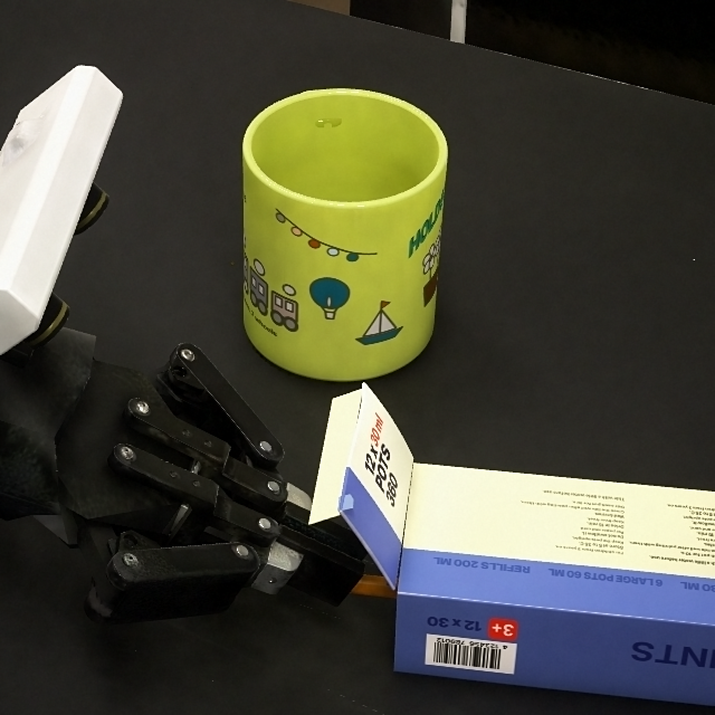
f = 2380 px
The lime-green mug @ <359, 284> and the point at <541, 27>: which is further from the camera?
As for the lime-green mug @ <359, 284> and the point at <541, 27>, the farther away is the point at <541, 27>.
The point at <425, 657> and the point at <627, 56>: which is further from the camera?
As for the point at <425, 657> and the point at <627, 56>, the farther away is the point at <627, 56>.
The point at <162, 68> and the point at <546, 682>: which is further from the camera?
As for the point at <162, 68> and the point at <546, 682>, the farther away is the point at <162, 68>.
